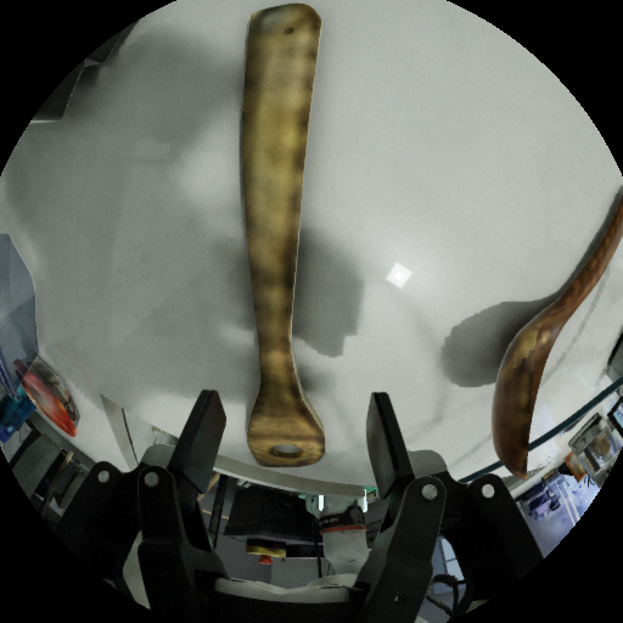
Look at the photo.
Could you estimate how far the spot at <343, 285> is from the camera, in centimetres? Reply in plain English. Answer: 9.9 centimeters from the camera.
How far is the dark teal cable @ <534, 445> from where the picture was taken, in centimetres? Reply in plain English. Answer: That's 12.6 centimeters.
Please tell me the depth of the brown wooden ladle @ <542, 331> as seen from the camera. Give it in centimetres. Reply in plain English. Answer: About 10.7 centimeters.
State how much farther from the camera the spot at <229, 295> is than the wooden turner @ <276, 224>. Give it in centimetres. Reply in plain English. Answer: Depth difference is 2.5 centimeters.
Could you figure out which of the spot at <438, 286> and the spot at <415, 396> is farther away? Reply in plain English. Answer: The spot at <415, 396> is more distant.
